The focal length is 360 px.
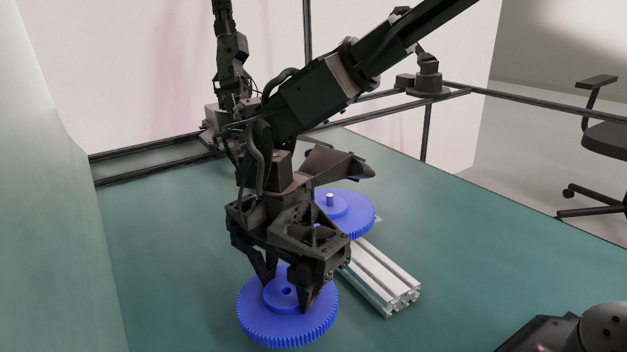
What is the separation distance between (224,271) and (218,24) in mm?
558

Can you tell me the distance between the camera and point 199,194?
0.791 meters

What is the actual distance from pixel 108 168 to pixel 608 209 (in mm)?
2149

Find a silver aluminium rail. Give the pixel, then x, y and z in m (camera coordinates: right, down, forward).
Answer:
(389, 289), at (0.101, 0.151, 0.480)

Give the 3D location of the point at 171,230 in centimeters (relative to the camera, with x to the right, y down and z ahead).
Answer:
(-26.3, 10.2, 67.0)

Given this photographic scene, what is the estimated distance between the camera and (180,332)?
466 mm

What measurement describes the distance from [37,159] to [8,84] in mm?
91

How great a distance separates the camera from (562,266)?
547 millimetres

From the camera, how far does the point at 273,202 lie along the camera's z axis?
37.1cm

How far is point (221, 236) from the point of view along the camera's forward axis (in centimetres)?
64.9

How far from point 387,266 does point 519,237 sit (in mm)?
257

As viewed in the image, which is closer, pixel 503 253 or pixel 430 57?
pixel 503 253

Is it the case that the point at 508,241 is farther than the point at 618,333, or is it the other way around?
the point at 508,241

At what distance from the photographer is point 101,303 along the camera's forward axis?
0.439m

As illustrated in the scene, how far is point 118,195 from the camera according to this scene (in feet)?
2.617

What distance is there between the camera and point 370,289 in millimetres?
484

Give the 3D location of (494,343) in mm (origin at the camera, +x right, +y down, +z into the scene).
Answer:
(217, 201, 435)

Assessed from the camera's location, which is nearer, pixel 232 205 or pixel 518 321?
pixel 232 205
